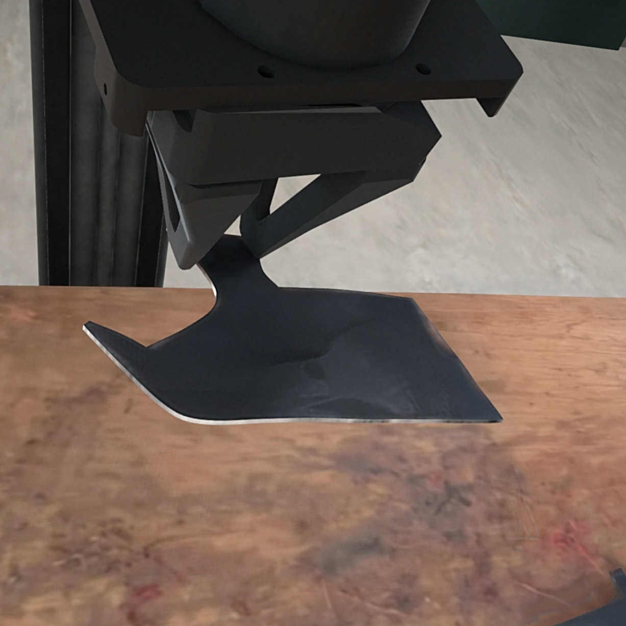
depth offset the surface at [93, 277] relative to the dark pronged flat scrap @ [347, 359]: 398 mm
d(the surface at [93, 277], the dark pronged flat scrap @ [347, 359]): 444 mm
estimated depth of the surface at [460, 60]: 179 mm
